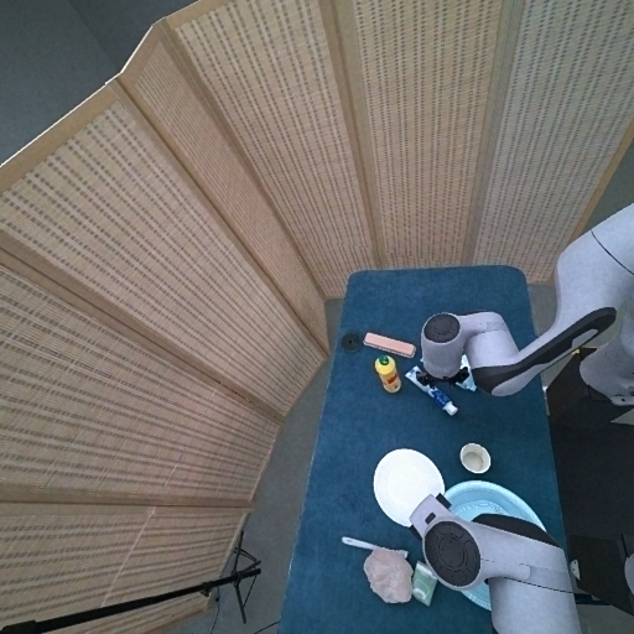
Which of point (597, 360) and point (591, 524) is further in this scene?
point (591, 524)

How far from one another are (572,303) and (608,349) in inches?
19.81

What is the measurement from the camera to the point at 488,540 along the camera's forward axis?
0.402m

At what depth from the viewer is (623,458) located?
1253 millimetres

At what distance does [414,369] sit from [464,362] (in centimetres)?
17.5

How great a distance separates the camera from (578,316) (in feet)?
1.573

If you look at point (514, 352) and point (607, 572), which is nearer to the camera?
point (514, 352)

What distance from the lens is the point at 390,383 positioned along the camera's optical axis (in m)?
1.017

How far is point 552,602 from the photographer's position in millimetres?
364

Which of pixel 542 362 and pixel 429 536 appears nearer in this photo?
pixel 429 536

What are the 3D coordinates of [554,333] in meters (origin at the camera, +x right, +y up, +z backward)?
(0.397, -0.028, -0.508)

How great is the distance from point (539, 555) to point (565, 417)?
942 millimetres

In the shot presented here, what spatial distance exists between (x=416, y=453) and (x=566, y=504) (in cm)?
81.5

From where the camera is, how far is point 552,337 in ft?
1.673

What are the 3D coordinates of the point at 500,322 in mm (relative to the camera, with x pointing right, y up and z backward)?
(382, -12, -631)

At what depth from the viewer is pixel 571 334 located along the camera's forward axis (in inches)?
19.22

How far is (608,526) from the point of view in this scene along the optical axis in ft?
3.826
